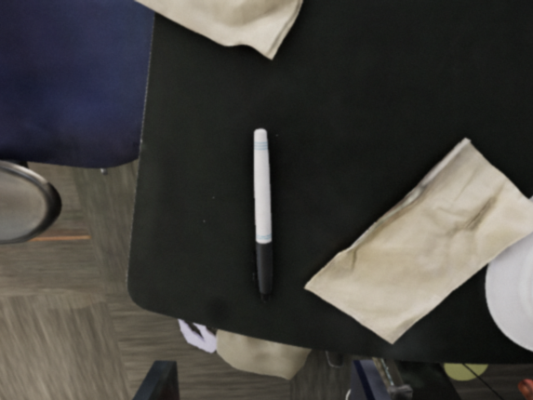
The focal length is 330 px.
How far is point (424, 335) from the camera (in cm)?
30.3
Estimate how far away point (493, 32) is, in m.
0.216
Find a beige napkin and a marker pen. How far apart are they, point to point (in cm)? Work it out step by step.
Beige napkin: pixel (393, 279), depth ≈ 28.0 cm
Marker pen: pixel (262, 180), depth ≈ 23.9 cm
Difference across the image ≈ 13.4 cm
Depth difference = 28.0 − 23.9 = 4.1 cm
Total distance = √(difference across the image² + depth difference²) = √(13.4² + 4.1²) = 14.0 cm
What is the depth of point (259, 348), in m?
1.054
